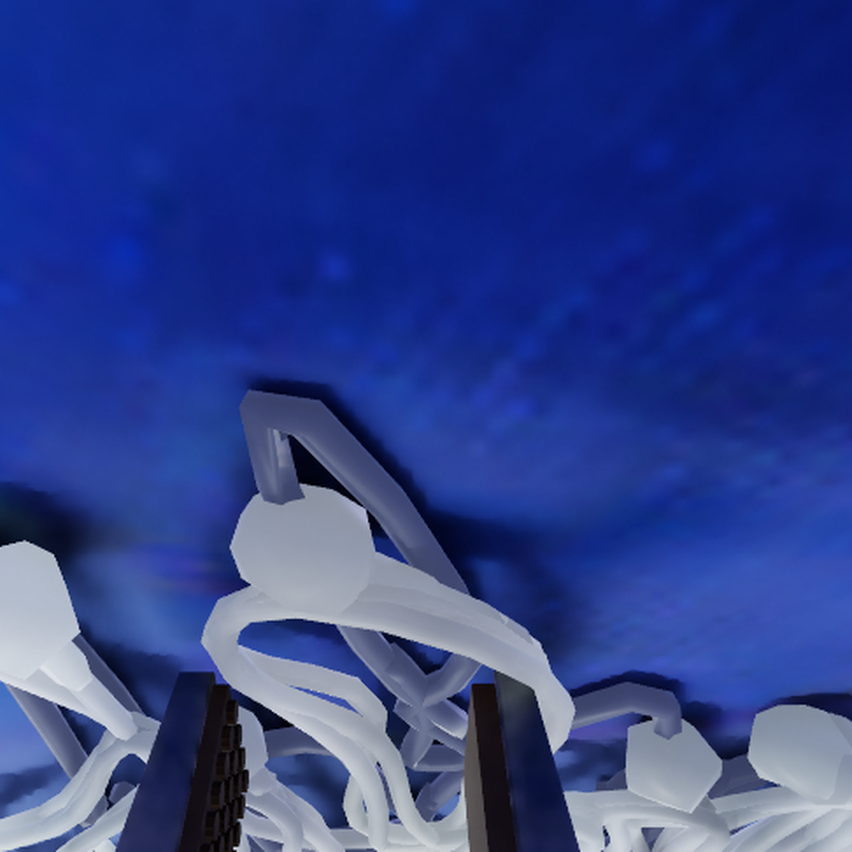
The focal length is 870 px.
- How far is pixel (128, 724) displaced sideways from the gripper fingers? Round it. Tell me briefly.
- That's 0.03m left.
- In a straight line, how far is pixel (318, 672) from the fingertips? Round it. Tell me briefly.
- That's about 0.01m.
